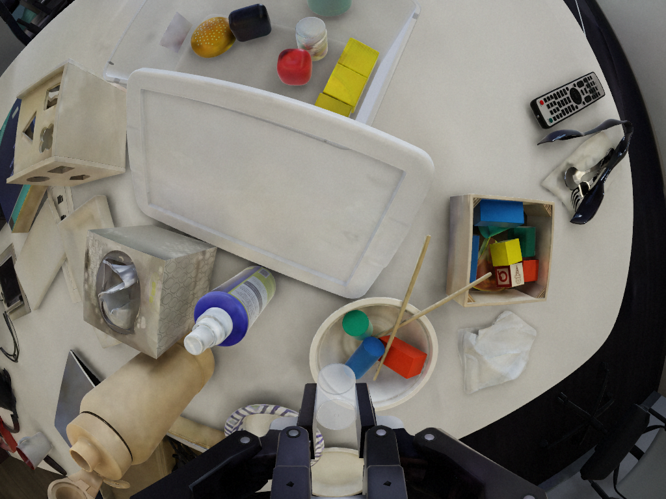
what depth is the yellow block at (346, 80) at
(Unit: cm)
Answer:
roughly 30.5 cm
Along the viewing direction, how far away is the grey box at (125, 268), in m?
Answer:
roughly 0.237 m
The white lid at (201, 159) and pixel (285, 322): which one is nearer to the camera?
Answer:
the white lid at (201, 159)
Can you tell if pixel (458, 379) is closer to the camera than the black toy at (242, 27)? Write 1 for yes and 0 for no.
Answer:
0
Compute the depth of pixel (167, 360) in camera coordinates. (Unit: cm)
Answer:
roughly 28.8 cm
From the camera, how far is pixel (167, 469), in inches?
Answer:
roughly 14.6 in
